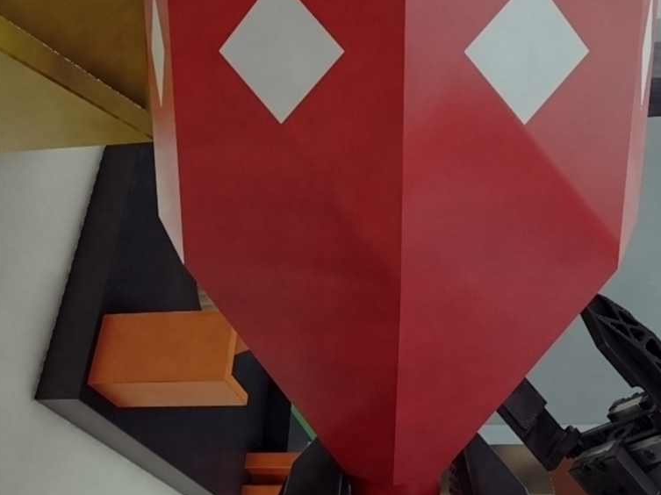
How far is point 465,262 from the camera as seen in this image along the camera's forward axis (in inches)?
2.49

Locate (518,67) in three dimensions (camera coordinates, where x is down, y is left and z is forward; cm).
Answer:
(-1.5, -1.5, 6.0)

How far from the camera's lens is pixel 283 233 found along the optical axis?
6.6 centimetres

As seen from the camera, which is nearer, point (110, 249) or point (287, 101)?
point (287, 101)

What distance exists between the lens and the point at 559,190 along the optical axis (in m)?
0.064

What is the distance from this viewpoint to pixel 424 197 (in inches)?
2.38

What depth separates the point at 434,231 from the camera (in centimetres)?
6.1

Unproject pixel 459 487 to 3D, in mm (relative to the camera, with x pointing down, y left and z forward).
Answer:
(32, -17, 98)

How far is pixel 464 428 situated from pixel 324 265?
32 millimetres

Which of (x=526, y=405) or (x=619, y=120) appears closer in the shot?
(x=619, y=120)

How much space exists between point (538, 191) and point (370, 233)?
0.015 m

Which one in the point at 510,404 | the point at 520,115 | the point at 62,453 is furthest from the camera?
the point at 510,404

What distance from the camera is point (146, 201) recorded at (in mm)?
187

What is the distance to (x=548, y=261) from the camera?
0.066 meters

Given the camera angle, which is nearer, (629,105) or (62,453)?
(629,105)

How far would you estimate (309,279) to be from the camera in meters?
0.066

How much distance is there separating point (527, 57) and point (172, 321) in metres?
0.116

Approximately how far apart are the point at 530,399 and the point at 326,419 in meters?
0.360

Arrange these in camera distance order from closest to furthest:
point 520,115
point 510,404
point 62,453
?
1. point 520,115
2. point 62,453
3. point 510,404

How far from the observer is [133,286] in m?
0.178

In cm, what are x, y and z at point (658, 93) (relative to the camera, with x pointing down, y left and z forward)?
(-5.1, -10.8, 23.9)

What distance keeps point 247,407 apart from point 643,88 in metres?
0.206

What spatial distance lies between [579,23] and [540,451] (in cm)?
38.8
